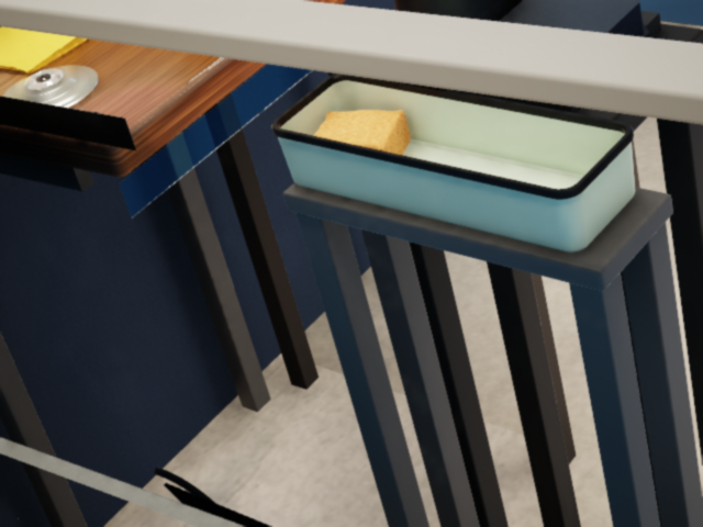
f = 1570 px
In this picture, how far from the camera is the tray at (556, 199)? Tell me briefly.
Approximately 3.6 feet.

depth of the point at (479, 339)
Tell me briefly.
Maybe 6.9 feet.

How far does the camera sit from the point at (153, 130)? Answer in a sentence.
The point at (153, 130) sits about 4.3 feet away.

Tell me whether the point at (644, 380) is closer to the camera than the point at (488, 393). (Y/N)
Y

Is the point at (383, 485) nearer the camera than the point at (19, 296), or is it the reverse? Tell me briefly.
Going with the point at (383, 485).

